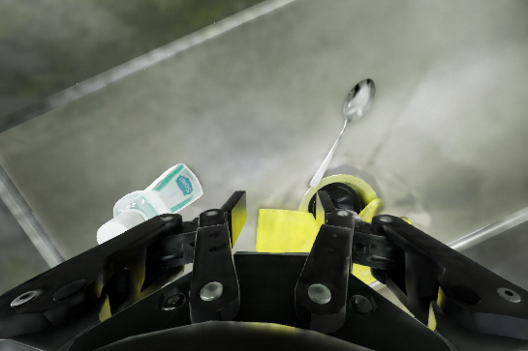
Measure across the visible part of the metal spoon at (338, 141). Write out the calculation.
True size ≈ 15.3 cm
Edges: (316, 186), (370, 79)
Size in the image = √((370 − 316)² + (186 − 79)²) = 120 px
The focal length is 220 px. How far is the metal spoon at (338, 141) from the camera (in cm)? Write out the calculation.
Distance from the camera = focal length × true size / size in the image = 220 × 15.3 / 120 = 28.1 cm
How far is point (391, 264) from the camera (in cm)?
9.6
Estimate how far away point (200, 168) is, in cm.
27.6
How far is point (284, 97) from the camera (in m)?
0.27
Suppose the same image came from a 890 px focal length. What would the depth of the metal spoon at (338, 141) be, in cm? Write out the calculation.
Distance from the camera = focal length × true size / size in the image = 890 × 15.3 / 120 = 113.5 cm
